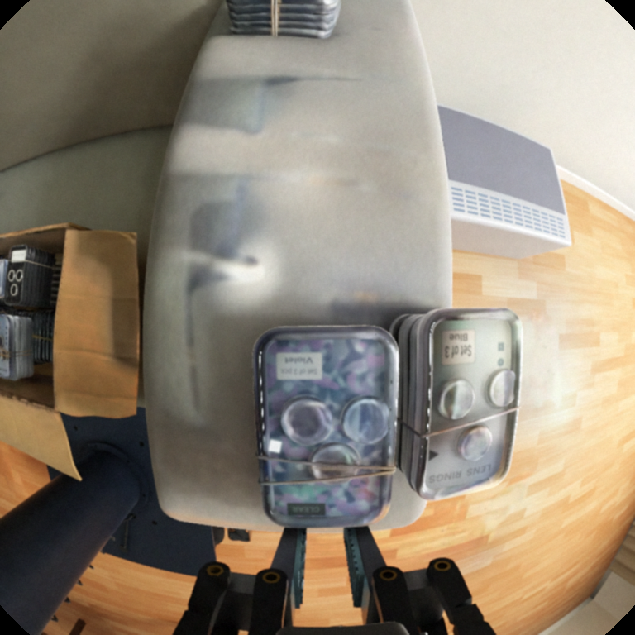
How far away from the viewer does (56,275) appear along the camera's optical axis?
0.305 meters

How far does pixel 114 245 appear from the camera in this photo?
10.36 inches

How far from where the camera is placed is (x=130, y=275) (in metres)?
0.275

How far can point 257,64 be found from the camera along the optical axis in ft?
0.529

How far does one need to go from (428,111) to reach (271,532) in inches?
43.52

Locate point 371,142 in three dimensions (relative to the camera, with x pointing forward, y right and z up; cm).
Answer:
(16.0, 3.4, 10.9)

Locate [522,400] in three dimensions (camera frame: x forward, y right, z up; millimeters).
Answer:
(912, 788, -319)

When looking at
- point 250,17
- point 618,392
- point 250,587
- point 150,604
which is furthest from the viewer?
point 618,392

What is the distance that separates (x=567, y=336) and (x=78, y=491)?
1625 mm

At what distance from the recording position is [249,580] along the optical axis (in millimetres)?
73

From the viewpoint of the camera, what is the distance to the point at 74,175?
1.173 ft

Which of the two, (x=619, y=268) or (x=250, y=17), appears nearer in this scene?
(x=250, y=17)

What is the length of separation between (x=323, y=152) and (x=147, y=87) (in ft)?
1.175

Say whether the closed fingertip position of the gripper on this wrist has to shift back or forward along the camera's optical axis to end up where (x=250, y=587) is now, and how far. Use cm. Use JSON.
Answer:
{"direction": "back", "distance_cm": 6.5}

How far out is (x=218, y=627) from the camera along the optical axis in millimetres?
63

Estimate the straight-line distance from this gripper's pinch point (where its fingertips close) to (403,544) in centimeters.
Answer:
108.6

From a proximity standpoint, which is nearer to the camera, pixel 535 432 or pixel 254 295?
pixel 254 295

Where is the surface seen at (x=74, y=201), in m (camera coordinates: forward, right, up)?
(0.359, -0.418, 0.200)

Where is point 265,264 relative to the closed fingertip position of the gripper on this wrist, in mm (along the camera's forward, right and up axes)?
(25, -33, 143)

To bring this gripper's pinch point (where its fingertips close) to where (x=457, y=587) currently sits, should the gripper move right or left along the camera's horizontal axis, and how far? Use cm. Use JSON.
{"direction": "right", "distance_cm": 4.1}

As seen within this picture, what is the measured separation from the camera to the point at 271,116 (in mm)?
161

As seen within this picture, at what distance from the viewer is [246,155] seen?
0.160 m

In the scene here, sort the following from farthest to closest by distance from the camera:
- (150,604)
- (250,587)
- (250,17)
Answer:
(150,604)
(250,17)
(250,587)

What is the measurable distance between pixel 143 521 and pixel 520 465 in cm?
133.4

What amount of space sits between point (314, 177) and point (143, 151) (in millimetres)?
405

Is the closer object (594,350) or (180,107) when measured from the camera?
(180,107)

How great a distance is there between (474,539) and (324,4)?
5.136ft
